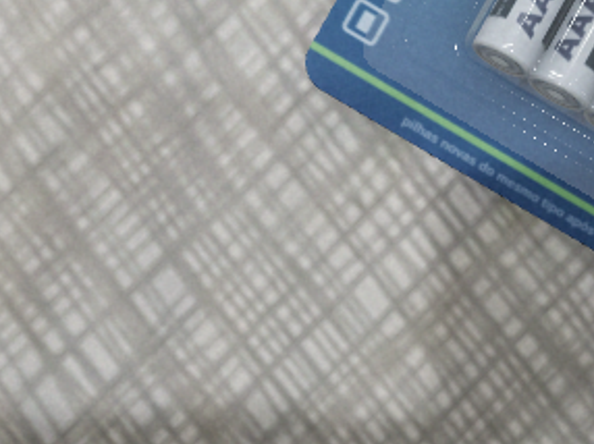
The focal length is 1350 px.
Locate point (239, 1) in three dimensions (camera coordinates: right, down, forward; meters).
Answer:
(-0.009, -0.035, 0.217)

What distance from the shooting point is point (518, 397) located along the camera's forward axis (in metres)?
0.218

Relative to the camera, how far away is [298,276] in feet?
0.708

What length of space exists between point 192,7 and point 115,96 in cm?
1.9

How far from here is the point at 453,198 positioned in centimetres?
21.9

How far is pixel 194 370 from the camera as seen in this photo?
214mm

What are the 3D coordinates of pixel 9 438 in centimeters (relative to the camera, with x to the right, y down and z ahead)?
(-4.5, 3.4, 21.1)

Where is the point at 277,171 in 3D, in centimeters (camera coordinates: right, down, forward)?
(-0.3, -0.8, 21.7)

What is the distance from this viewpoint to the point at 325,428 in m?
0.215

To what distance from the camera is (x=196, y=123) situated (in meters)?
0.216

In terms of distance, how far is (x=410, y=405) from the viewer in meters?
0.216

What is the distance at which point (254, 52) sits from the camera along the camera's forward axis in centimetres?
21.7

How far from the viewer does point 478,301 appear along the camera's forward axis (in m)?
0.218

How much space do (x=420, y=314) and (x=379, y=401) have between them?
16 mm
